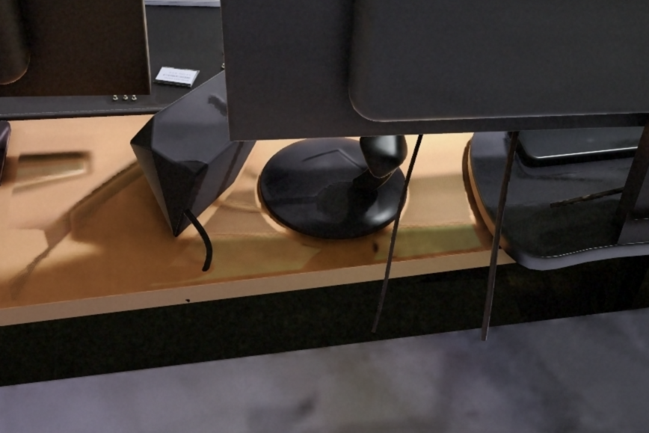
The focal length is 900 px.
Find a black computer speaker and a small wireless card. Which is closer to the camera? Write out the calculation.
Black computer speaker: at (189, 162), depth ≈ 57.0 cm
Small wireless card: at (182, 74), depth ≈ 72.8 cm
Compare the depths: 57.0 < 72.8
Closer: black computer speaker
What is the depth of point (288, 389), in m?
0.570
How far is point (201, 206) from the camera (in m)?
0.610
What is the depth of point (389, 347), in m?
0.601
